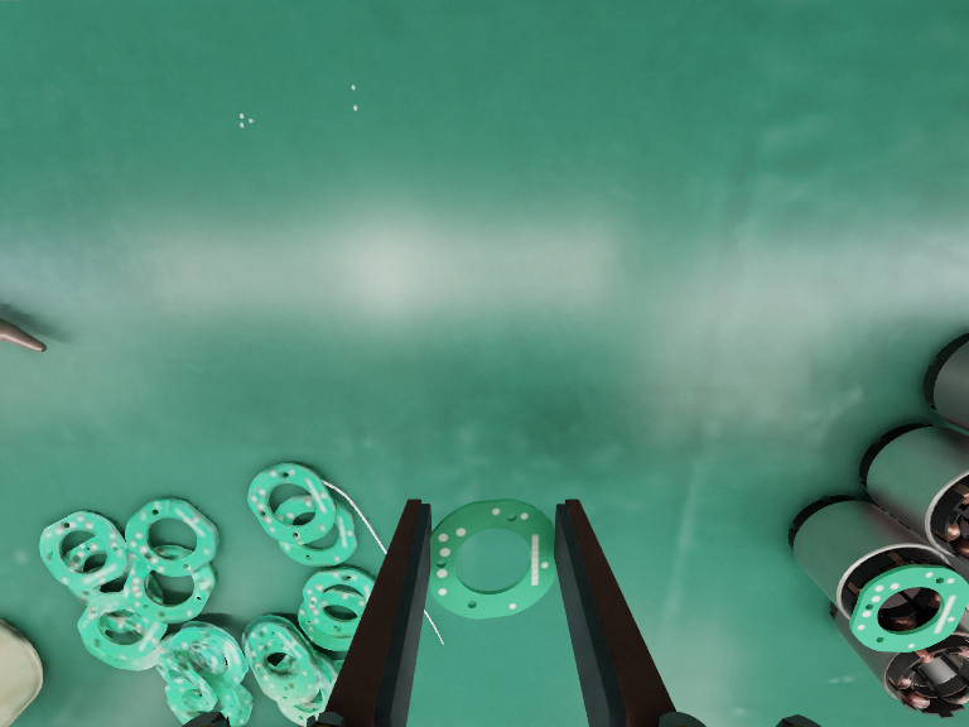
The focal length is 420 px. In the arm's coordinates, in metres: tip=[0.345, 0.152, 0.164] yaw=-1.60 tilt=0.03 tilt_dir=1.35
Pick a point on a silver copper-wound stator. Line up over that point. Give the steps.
Silver copper-wound stator: at (862, 544)
Spot straight below the gripper: (494, 430)
Offset right in the picture: about 0.152 m
Offset up in the picture: about -0.035 m
Picture right, in the arm's axes = (cos(yaw), sin(yaw)) = (cos(-1.60), sin(-1.60)) = (-0.029, -1.000)
Picture up, in the arm's axes = (-sin(yaw), cos(yaw)) = (1.000, -0.029)
Move = offset right * picture right + offset up * picture up = 0.152 * (-0.029, -1.000) + (-0.035) * (1.000, -0.029) = (-0.039, -0.151) m
Goal = tip + move = (0.345, 0.152) + (-0.039, -0.151) = (0.306, 0.001) m
Length of the move = sqrt((-0.039)^2 + (-0.151)^2) = 0.156 m
Lined up before moving (within 0.02 m)? 0.156 >= 0.02, so no
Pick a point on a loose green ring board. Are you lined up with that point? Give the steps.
Loose green ring board: at (208, 703)
Spot straight below the gripper: (494, 430)
Offset right in the picture: about -0.158 m
Offset up in the picture: about -0.161 m
Picture right, in the arm's axes = (cos(yaw), sin(yaw)) = (cos(-1.60), sin(-1.60)) = (-0.029, -1.000)
Picture up, in the arm's axes = (-sin(yaw), cos(yaw)) = (1.000, -0.029)
Move = offset right * picture right + offset up * picture up = -0.158 * (-0.029, -1.000) + (-0.161) * (1.000, -0.029) = (-0.156, 0.163) m
Goal = tip + move = (0.345, 0.152) + (-0.156, 0.163) = (0.189, 0.315) m
Length of the move = sqrt((-0.156)^2 + 0.163^2) = 0.226 m
Lined up (within 0.02 m)? 0.226 >= 0.02, so no
